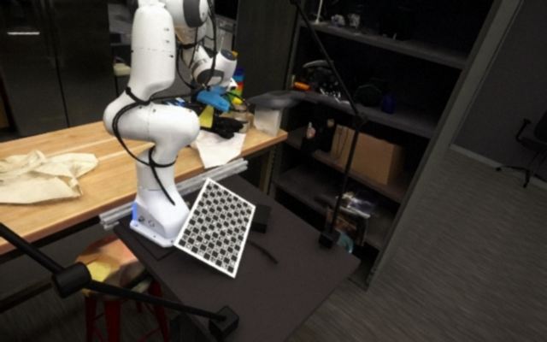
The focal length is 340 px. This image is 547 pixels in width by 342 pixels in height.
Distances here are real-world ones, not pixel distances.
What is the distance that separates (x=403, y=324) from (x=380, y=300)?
0.195 metres

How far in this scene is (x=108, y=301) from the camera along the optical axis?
1.313 m

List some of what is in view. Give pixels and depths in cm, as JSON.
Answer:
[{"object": "black cloth", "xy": [221, 129], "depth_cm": 168.2}, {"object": "black box", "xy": [257, 218], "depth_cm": 114.3}, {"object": "cream cloth", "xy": [29, 169], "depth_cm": 113.7}, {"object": "marker board", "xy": [227, 232], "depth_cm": 105.7}, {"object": "white cloth", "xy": [229, 150], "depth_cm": 155.9}, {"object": "white carton", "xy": [267, 118], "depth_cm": 176.5}]

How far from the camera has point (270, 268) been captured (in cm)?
102.8

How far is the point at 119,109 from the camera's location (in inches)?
34.43

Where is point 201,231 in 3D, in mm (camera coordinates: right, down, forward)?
(-216, 180, 1003)

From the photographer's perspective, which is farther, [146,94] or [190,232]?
[190,232]

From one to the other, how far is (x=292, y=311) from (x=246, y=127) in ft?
3.474

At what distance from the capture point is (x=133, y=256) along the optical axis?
1446 mm

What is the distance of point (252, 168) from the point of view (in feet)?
8.452

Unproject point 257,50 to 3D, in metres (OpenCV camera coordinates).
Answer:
(-0.101, -0.776, 2.149)

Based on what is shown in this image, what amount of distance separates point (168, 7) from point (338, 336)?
189.9 cm

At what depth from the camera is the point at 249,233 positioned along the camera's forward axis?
114.0 cm

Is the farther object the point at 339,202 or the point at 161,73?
the point at 339,202

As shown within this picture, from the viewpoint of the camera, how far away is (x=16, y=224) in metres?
1.027

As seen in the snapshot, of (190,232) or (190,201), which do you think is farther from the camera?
(190,201)

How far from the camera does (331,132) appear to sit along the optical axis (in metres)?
2.161

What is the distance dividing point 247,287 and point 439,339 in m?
1.717
